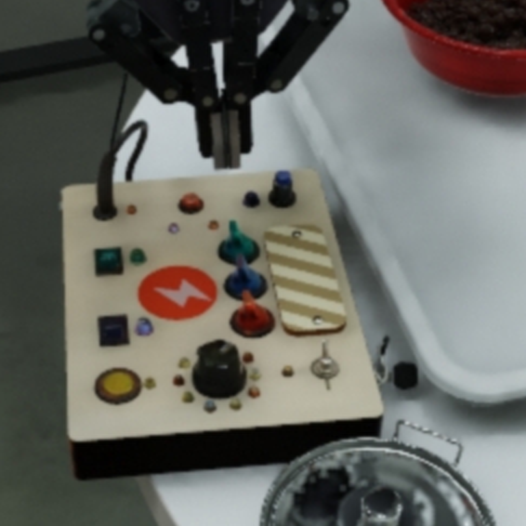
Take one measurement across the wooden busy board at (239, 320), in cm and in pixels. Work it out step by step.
Real size: about 14.9 cm
Endpoints: (65, 333), (356, 312)
Apparent size = sqrt((356 - 65)^2 + (333 - 312)^2) = 292 px
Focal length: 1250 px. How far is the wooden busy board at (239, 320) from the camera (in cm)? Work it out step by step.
Distance from the camera = focal length * real size / apparent size = 1250 * 14.9 / 292 = 63.8 cm
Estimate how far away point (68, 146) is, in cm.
205.0
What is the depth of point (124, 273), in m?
0.667
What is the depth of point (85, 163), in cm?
201.4
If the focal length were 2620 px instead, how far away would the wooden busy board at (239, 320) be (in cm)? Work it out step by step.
Distance from the camera = focal length * real size / apparent size = 2620 * 14.9 / 292 = 133.7 cm
